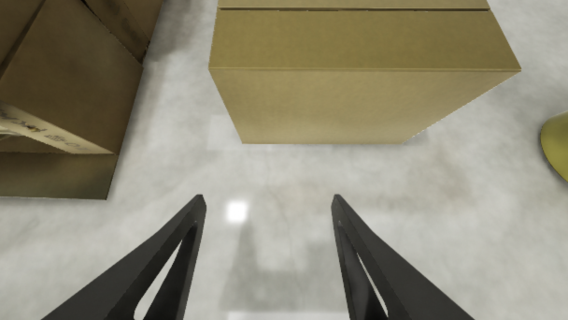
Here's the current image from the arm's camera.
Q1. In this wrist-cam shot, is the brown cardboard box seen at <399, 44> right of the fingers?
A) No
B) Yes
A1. B) Yes

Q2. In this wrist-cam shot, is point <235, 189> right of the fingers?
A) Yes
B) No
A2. B) No

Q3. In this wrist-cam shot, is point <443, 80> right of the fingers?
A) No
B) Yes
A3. B) Yes

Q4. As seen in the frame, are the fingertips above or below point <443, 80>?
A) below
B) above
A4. A) below

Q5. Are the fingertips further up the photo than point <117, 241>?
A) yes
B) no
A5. A) yes

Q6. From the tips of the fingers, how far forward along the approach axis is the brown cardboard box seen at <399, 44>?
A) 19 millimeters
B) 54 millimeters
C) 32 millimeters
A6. B) 54 millimeters

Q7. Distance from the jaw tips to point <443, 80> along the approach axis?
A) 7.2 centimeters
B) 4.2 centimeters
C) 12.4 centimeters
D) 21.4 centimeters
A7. B) 4.2 centimeters

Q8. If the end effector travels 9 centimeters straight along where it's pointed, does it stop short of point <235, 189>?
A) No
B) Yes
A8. A) No

